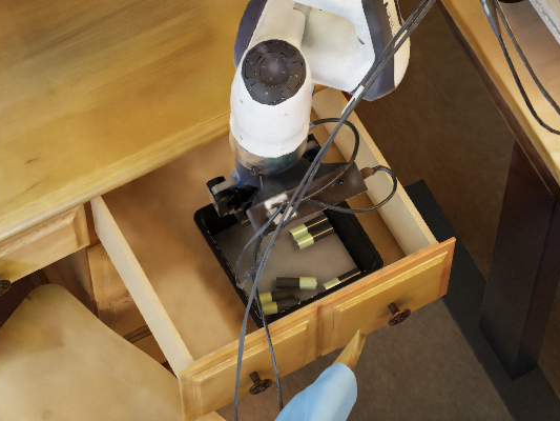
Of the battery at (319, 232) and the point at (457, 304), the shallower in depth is the battery at (319, 232).
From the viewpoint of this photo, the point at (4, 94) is 2.51 m away.
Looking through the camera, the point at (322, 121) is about 2.42 m away.
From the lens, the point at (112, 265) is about 2.68 m away.
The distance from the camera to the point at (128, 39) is 2.54 m.
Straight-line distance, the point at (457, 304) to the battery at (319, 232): 0.55 m.
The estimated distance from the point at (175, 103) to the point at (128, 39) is 0.10 m.
